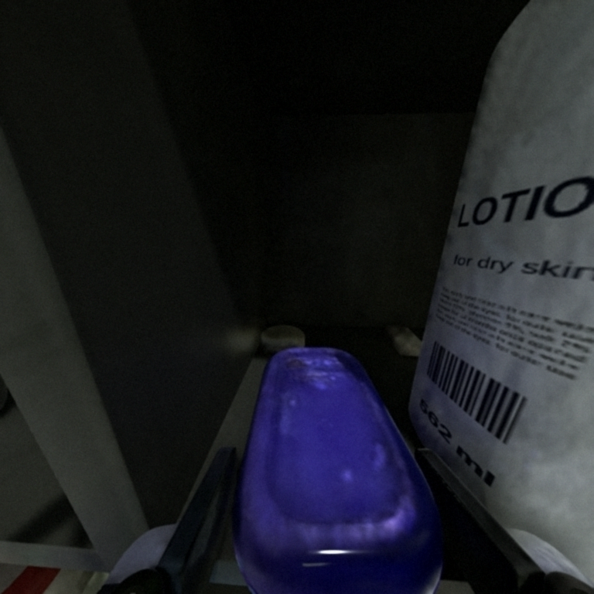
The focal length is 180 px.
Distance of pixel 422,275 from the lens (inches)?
About 8.8 inches.

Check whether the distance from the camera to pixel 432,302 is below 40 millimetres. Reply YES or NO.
NO.

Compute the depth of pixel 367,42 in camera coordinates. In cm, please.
About 11.7 centimetres.

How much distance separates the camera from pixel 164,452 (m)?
About 0.065 metres.

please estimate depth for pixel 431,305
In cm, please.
About 9.6 centimetres.

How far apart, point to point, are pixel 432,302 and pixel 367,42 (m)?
About 0.172 metres.

